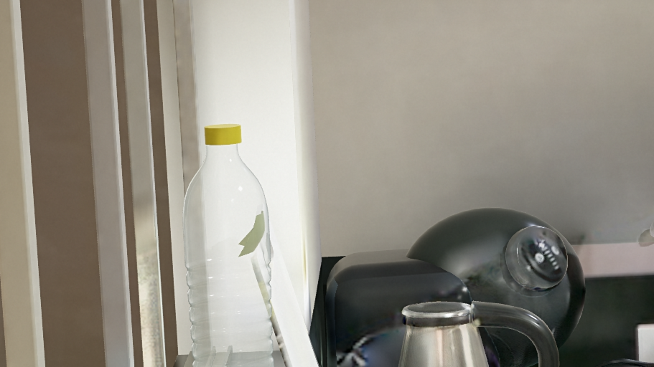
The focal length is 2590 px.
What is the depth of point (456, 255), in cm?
298.3
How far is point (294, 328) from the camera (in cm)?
249.0
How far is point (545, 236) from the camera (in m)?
2.973
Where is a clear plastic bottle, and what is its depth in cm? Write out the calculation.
Pixel: (242, 277)
Edges: (186, 276), (271, 272)
Apparent span = sqrt((271 - 186)**2 + (276 - 272)**2) = 85 px
Physical span ~ 7.0 cm
Distance from the camera = focal length * physical span / apparent span = 2590 * 7.0 / 85 = 213.3 cm
